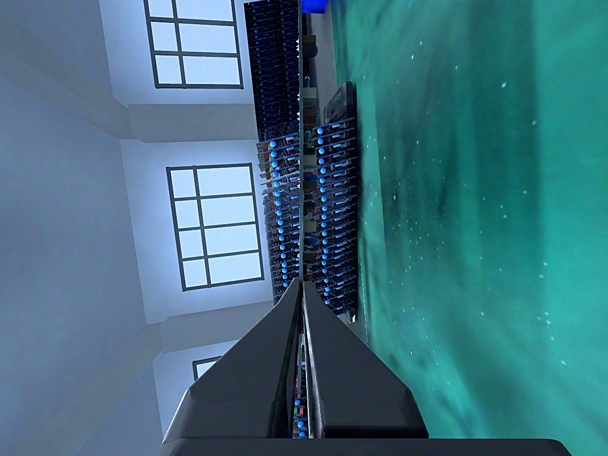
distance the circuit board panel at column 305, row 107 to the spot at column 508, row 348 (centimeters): 25.4
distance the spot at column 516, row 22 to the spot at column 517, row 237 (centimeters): 14.5
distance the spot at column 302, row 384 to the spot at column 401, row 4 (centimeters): 62.0
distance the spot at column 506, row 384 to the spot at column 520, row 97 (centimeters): 21.7
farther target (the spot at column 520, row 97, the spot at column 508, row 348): spot at column 508, row 348
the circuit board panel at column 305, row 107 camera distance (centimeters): 17.2
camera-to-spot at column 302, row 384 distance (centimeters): 41.8
